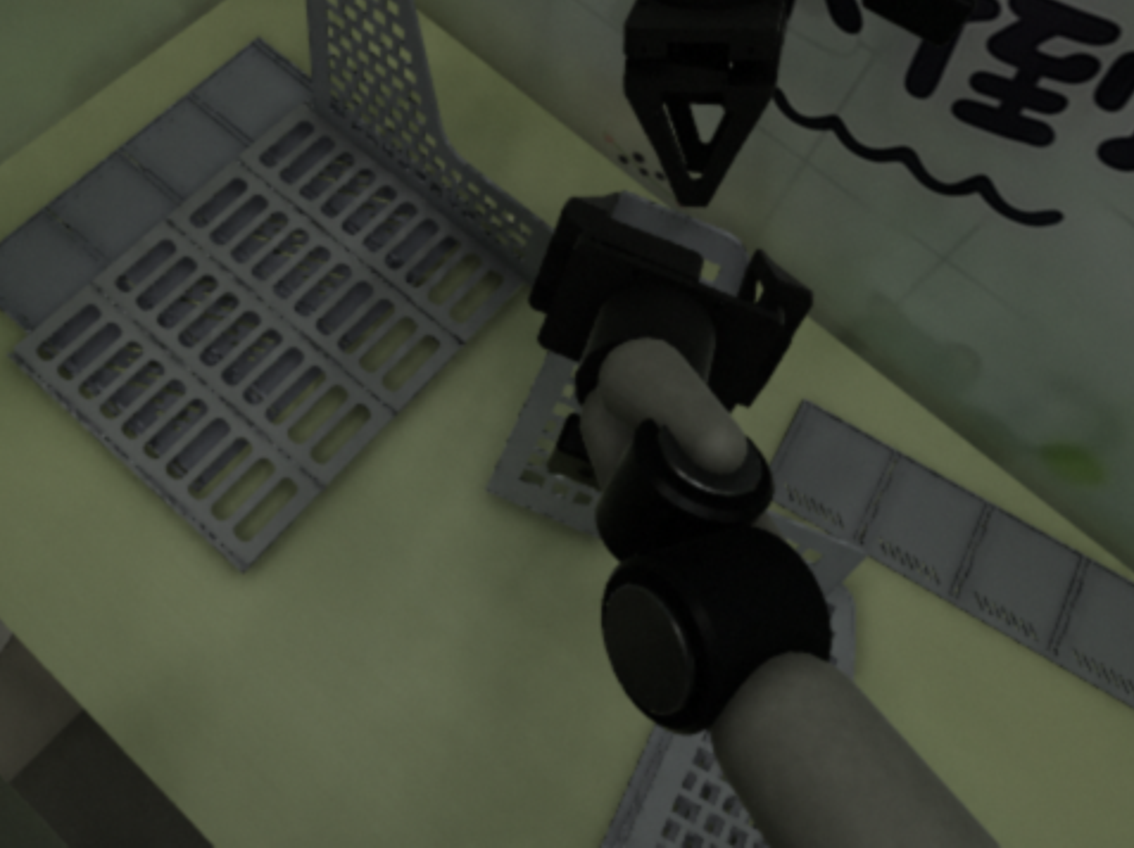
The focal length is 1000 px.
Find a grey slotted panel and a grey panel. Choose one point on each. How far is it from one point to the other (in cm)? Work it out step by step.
Grey slotted panel: at (177, 229), depth ≈ 80.3 cm
Grey panel: at (98, 219), depth ≈ 80.8 cm
Offset across the image ≈ 6.5 cm
Depth offset = 80.8 − 80.3 = 0.5 cm
Straight-line distance = √(offset across the image² + depth offset²) = √(6.5² + 0.5²) = 6.5 cm
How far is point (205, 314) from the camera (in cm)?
78.8
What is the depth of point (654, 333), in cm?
43.2
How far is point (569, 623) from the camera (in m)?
0.72
